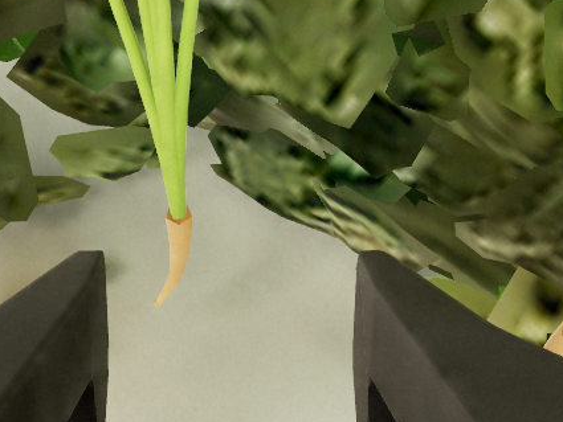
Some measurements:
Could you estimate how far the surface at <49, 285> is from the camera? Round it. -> 13 centimetres.
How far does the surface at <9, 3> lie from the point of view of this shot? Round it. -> 23 centimetres.
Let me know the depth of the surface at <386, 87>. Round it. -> 22 centimetres.
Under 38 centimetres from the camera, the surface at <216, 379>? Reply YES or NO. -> YES.
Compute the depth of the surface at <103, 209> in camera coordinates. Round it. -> 27 centimetres.
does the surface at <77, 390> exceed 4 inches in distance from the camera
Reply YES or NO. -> YES.
